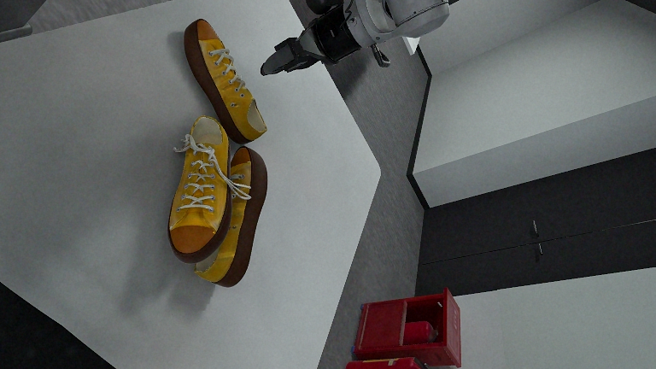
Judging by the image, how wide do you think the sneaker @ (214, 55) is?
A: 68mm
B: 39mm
A
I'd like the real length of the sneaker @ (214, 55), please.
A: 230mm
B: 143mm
A
